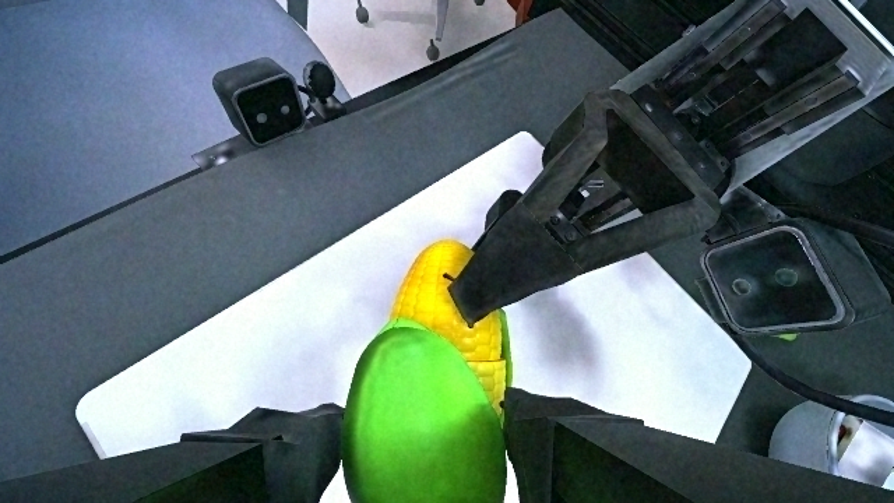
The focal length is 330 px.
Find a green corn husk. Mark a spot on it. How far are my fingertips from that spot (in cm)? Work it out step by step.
Where the fingertips would meet: pixel (424, 413), depth ≈ 7.6 cm
Green corn husk: pixel (396, 449), depth ≈ 6.3 cm
Ahead = object depth - fingertip depth = 6.3 - 7.6 = -1.3 cm
Right of the fingertips ≈ -0.5 cm
Down from the fingertips ≈ 0.0 cm
Straight-line distance = sqrt(ahead^2 + right^2 + down^2) = sqrt((-1.3)^2 + (-0.5)^2 + 0.0^2) = 1.4 cm
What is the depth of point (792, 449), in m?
0.22
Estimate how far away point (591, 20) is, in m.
0.41
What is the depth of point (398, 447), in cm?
6.2
